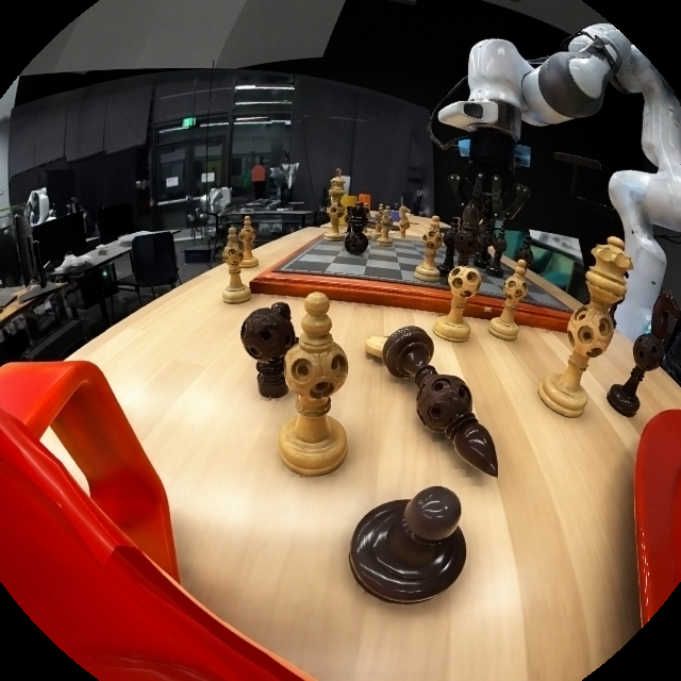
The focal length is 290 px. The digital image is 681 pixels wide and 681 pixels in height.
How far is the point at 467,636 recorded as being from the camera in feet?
0.15

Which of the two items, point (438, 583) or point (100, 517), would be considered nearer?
point (100, 517)

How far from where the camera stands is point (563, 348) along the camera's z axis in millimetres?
212

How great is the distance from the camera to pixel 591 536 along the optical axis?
0.213 feet

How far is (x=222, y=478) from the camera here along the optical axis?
96 mm

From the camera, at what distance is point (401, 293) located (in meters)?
0.26

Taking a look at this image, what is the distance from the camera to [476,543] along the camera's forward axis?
75mm

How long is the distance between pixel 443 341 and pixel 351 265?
151 millimetres

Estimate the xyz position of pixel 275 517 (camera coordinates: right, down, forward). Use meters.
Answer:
(-0.023, 0.061, 0.084)

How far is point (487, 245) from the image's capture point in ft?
1.19

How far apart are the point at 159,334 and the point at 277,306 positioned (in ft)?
0.37

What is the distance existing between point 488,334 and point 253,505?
0.22m

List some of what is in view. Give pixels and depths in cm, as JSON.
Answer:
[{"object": "light pawn", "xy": [236, 287], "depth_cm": 24.9}]

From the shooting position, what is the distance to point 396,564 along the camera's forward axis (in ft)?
0.20

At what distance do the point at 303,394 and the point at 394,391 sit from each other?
79 mm

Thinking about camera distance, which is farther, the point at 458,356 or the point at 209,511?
the point at 458,356

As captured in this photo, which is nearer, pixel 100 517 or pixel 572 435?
pixel 100 517

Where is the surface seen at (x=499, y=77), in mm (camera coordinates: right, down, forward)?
(227, -376, 240)
